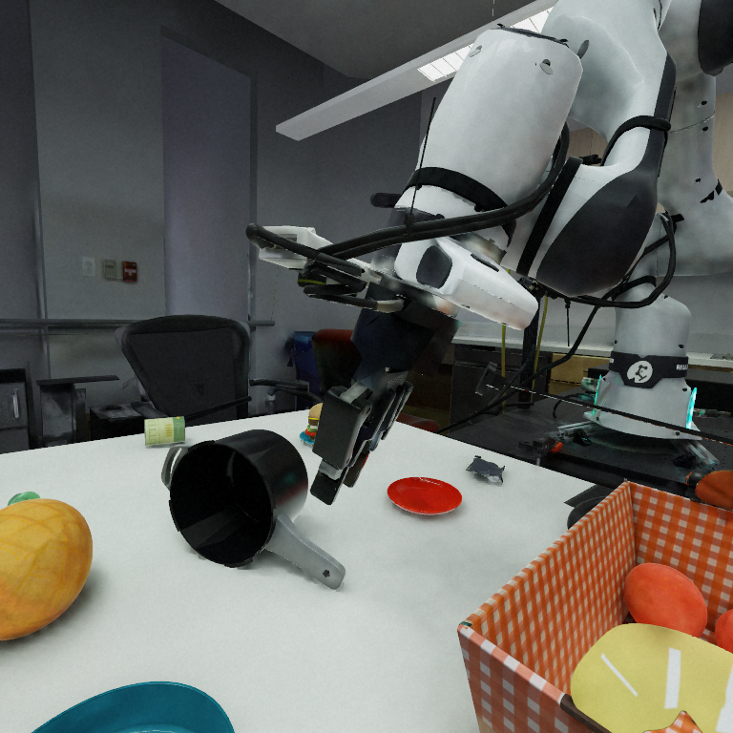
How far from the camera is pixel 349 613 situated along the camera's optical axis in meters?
0.319

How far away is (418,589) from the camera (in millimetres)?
351

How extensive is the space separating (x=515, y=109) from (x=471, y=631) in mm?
279

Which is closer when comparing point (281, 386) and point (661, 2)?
point (661, 2)

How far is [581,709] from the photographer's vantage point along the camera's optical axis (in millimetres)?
142

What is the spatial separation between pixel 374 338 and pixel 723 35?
0.535 metres

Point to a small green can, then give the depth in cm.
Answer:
(157, 429), 66.7 cm

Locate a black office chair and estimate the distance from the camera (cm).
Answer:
[170,356], 139.2 cm

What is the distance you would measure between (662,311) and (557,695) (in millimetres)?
719

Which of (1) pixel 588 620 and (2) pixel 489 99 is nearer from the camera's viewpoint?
(2) pixel 489 99

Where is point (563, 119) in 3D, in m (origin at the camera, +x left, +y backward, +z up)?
(-0.127, -0.261, 0.159)

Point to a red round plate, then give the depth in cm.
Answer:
[447,496], 52.4 cm

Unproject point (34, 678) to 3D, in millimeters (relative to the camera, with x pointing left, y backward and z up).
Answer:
(207, -253, -195)

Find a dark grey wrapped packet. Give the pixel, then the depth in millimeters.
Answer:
[484, 471], 602 millimeters

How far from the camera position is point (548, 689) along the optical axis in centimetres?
15.0

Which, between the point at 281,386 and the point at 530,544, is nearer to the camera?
the point at 530,544

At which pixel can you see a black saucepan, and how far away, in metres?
(258, 481), 0.445 metres

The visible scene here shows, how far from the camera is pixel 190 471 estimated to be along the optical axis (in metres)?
0.403

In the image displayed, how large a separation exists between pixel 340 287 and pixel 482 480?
0.475 metres

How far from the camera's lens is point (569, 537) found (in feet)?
0.841

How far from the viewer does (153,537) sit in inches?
16.18

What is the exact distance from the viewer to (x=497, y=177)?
252 mm
